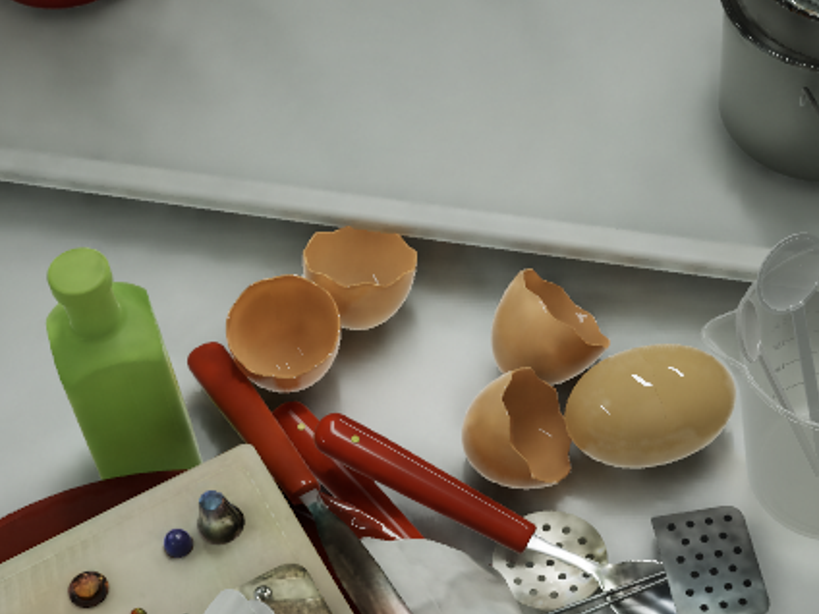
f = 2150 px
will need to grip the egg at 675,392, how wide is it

2.4 inches.

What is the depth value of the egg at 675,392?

30.5 inches.

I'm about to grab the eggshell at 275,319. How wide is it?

1.7 inches.

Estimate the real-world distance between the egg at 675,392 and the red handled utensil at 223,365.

6.8 inches.

